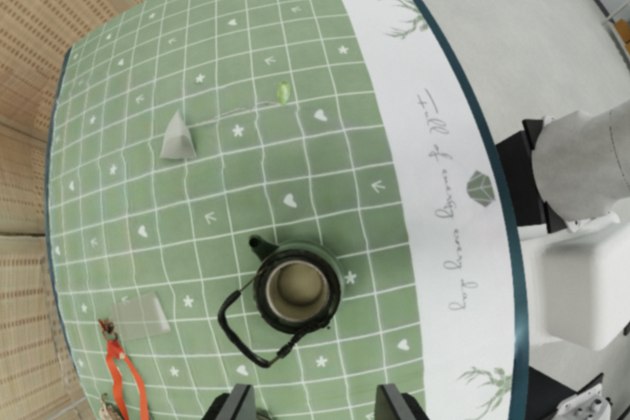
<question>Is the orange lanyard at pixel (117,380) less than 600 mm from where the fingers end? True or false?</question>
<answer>True.</answer>
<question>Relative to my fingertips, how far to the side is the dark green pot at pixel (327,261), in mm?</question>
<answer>Right 11 mm.</answer>
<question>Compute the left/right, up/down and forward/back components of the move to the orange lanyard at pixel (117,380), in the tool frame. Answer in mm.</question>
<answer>Left 284 mm, then down 140 mm, then forward 187 mm.</answer>
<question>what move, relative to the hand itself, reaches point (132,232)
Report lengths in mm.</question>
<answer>Left 236 mm, then up 76 mm, then forward 198 mm.</answer>
